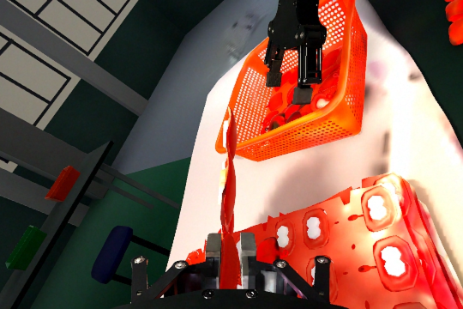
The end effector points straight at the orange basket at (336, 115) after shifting 14.2 cm to the right and 4.8 cm up.
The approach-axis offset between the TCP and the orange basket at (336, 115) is 24.5 cm.
